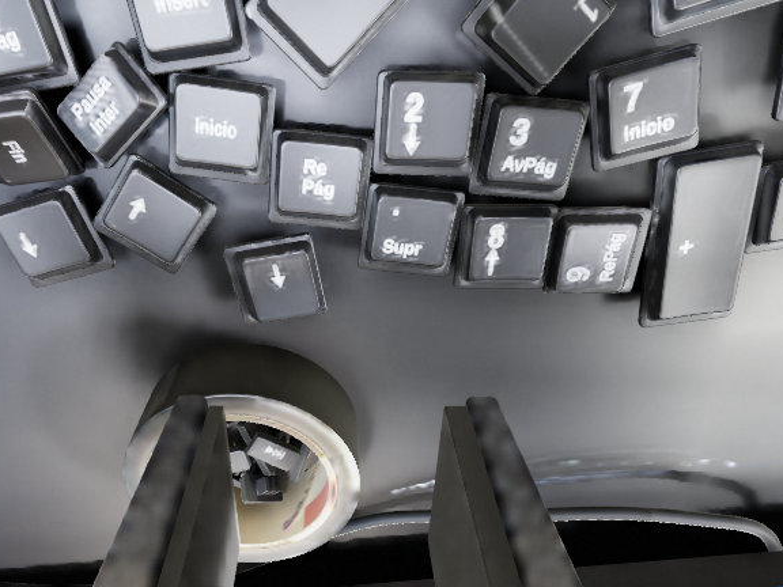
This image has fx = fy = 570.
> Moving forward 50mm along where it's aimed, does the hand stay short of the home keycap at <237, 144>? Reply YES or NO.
NO.
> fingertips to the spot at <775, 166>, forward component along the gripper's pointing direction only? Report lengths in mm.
Roughly 39mm.
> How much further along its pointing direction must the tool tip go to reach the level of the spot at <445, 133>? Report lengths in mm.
Roughly 37mm.
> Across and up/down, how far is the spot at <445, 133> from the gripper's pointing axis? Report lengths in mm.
Right 18mm, then up 41mm.
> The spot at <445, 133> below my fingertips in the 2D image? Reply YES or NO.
NO.
